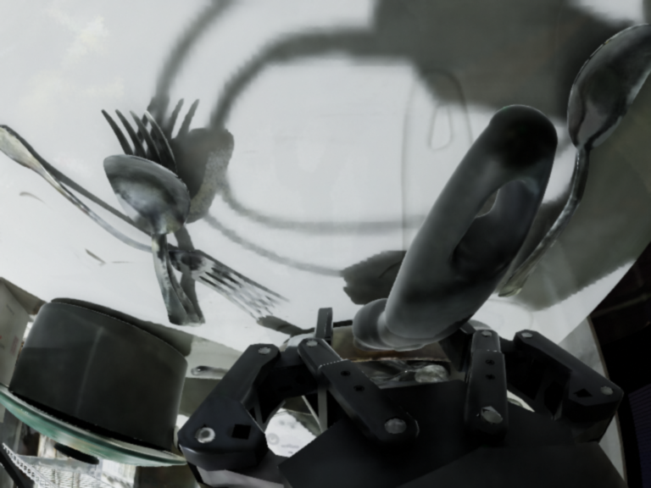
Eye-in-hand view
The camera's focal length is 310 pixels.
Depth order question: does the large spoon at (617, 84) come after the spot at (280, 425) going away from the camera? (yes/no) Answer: no
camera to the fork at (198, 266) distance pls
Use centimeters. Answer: approx. 15.9 centimeters
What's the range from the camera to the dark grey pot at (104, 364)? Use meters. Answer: approx. 0.190 meters
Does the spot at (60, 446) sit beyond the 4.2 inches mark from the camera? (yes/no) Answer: yes
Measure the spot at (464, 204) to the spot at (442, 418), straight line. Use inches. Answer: approx. 2.4 inches
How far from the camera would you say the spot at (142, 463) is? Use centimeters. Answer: approx. 18.2 centimeters
